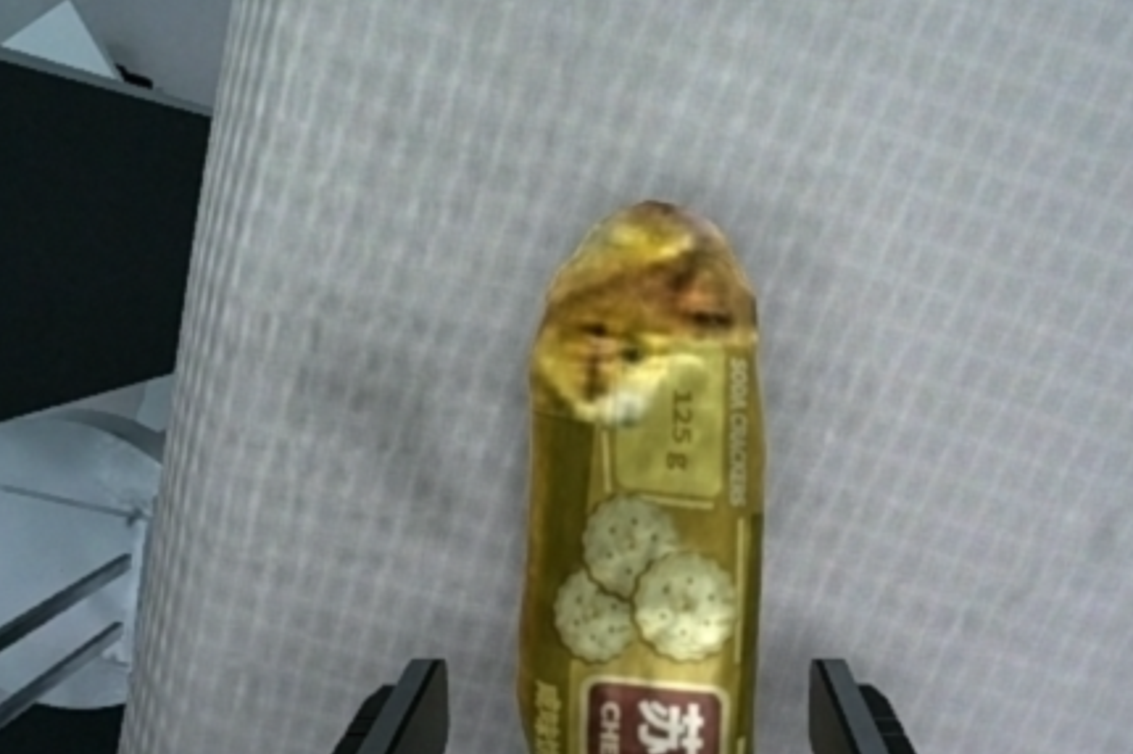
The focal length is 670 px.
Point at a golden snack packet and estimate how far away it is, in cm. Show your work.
Location: (623, 736)
Edge pixels: (524, 569), (760, 578)
Span in pixels = √((760 − 524)² + (578 − 569)²) = 236 px
Actual span ≈ 5.0 cm
Depth = focal length × actual span ÷ span in pixels = 670 × 5.0 ÷ 236 = 14.2 cm
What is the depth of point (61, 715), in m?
0.54
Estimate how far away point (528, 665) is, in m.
0.14
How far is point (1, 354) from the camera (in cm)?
26.1
